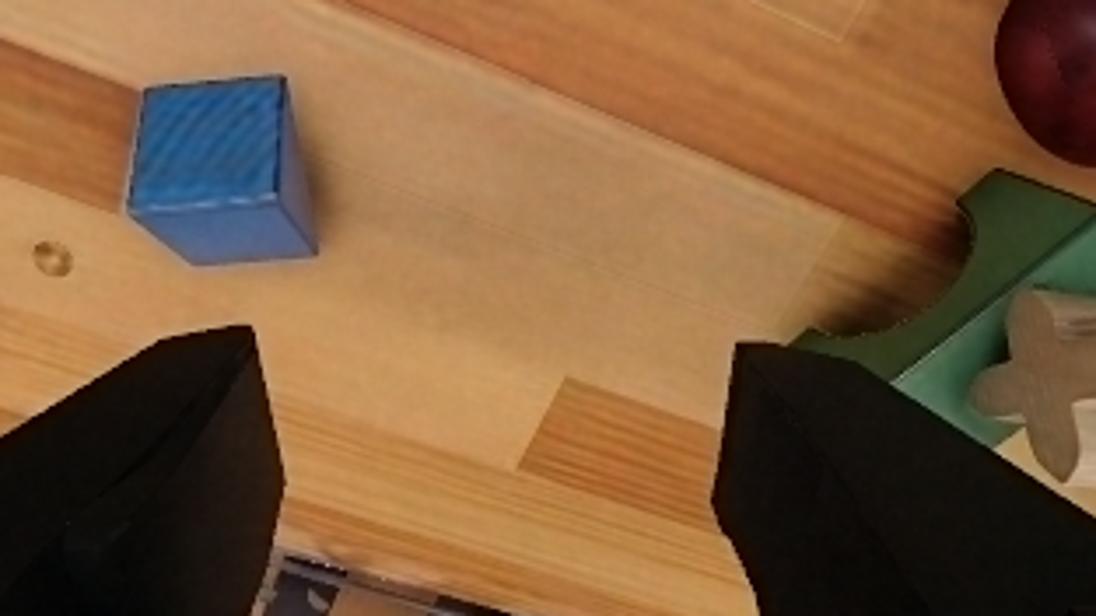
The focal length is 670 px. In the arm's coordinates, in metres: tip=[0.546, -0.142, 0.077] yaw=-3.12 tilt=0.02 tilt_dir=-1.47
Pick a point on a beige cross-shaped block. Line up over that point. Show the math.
Beige cross-shaped block: at (1094, 365)
Where the gripper would land: (487, 219)
Offset right in the image ≈ 0.094 m
Offset up in the image ≈ -0.008 m
Image right, in the arm's axes = (cos(yaw), sin(yaw)) = (cos(-3.12), sin(-3.12)) = (-1.000, -0.022)
Image up, in the arm's axes = (-sin(yaw), cos(yaw)) = (0.022, -1.000)
Move = offset right × image right + offset up × image up = 0.094 × (-1.000, -0.022) + (-0.008) × (0.022, -1.000) = (-0.094, 0.006) m
New position = tip + move = (0.546, -0.142) + (-0.094, 0.006) = (0.452, -0.136) m
Length of the move = √((-0.094)² + 0.006²) = 0.094 m
Lined up before moving (within 0.02 m)? 0.094 ≥ 0.02, so no
